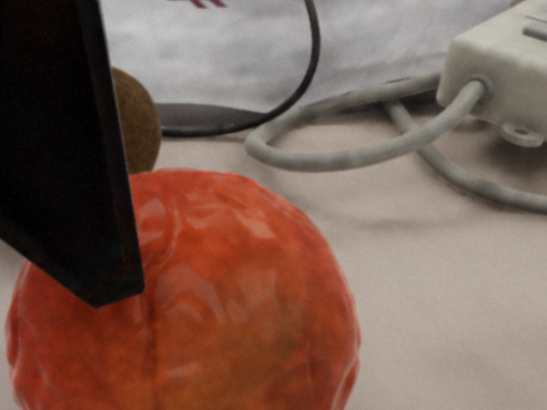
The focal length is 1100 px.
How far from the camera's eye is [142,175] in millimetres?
230

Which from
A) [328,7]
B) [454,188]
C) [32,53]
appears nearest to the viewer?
[32,53]

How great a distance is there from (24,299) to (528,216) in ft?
0.704

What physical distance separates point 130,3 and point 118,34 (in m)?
0.023

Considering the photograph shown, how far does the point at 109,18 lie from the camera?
1.471ft

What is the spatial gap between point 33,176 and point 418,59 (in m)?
0.319

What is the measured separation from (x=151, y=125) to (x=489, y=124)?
0.546 feet

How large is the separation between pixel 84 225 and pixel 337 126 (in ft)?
0.918

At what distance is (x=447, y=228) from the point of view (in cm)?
37.2

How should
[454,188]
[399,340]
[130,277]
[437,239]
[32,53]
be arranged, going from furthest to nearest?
[454,188] → [437,239] → [399,340] → [130,277] → [32,53]

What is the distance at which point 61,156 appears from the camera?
0.163 meters

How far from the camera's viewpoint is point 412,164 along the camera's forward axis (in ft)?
1.360

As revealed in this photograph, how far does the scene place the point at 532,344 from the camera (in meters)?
0.315

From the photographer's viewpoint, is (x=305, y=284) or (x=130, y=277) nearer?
(x=130, y=277)

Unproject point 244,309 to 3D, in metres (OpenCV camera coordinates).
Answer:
(-0.005, 0.020, 0.207)

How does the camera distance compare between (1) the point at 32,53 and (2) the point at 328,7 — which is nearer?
(1) the point at 32,53

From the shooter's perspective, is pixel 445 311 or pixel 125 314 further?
pixel 445 311

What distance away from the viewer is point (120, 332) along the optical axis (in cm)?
20.5

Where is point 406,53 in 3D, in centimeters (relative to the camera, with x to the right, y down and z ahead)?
(5.7, -6.4, 46.6)

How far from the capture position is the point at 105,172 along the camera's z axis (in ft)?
0.543

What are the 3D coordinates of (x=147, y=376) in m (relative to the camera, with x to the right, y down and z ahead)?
(-0.023, 0.032, 0.204)

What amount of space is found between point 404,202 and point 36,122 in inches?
9.55

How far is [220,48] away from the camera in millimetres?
452
